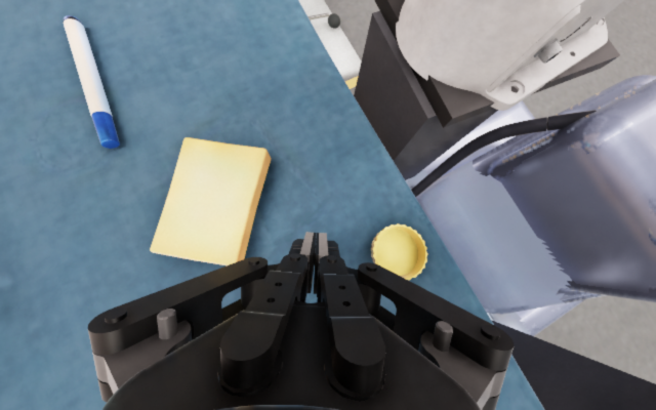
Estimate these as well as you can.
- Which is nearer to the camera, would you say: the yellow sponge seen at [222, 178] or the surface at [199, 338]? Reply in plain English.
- That would be the surface at [199, 338].
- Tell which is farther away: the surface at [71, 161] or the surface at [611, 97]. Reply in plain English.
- Looks like the surface at [611, 97].
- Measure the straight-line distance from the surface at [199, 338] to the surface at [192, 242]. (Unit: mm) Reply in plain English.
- It's about 137 mm.
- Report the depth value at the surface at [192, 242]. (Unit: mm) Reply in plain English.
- It's 184 mm away.
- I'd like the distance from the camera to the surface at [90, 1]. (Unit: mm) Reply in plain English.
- It's 254 mm away.
